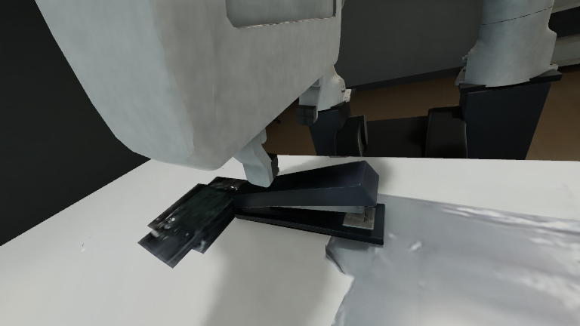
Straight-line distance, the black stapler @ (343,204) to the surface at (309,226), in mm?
I'd say 51 millimeters.

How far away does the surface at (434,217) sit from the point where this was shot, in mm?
About 164 millimeters.

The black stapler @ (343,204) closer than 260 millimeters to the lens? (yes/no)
yes

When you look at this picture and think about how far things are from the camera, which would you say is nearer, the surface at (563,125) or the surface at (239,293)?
Pretty sure it's the surface at (239,293).

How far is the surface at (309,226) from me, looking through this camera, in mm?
Its depth is about 186 millimeters.

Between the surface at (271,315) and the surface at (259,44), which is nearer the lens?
The closer one is the surface at (259,44).

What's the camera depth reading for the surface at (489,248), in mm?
Estimated at 133 millimeters.

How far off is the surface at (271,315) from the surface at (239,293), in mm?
Somewhere around 36 millimeters.

